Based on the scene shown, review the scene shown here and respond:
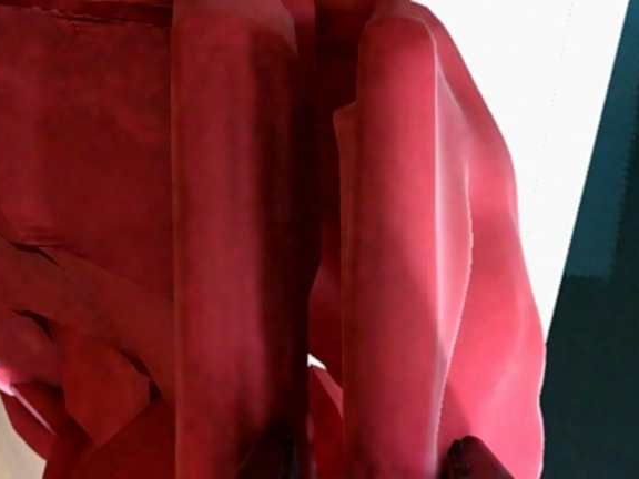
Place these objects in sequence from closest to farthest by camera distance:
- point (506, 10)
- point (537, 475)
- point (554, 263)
point (537, 475) → point (506, 10) → point (554, 263)

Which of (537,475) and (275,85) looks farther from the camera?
(537,475)

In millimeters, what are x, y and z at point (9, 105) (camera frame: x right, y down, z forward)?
(-47, -20, 128)

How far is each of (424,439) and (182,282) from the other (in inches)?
1.17

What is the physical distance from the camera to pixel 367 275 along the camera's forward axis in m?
0.065

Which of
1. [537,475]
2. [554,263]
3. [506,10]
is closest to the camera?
[537,475]

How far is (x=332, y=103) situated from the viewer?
0.416ft

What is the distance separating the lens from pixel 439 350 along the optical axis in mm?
74

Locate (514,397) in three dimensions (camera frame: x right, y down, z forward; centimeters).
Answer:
(2.5, 2.1, 10.9)

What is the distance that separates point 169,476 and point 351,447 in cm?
9.7

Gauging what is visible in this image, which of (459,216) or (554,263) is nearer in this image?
(459,216)

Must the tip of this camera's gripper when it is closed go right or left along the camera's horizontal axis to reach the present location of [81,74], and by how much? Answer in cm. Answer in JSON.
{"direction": "left", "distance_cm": 3.9}

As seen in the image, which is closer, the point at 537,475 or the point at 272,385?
the point at 272,385

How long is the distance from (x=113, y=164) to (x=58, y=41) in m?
0.018

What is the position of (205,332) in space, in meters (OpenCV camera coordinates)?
(-0.012, 0.010, 0.086)

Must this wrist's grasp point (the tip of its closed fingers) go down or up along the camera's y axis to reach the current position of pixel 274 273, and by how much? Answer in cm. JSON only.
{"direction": "up", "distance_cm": 2.6}

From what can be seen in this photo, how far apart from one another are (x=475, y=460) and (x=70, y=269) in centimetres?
9.3

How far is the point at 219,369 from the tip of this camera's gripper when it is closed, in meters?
0.025

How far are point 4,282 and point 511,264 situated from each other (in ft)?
0.457

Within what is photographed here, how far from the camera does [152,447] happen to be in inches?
6.84

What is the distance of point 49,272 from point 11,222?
1.7cm

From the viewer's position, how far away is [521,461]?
113 millimetres

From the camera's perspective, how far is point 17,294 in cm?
20.6

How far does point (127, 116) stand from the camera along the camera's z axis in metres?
0.117

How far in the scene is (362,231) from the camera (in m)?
0.064

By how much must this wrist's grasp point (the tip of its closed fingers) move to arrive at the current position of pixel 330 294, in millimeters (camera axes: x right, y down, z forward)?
(-3, -18, 69)

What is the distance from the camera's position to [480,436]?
0.099m
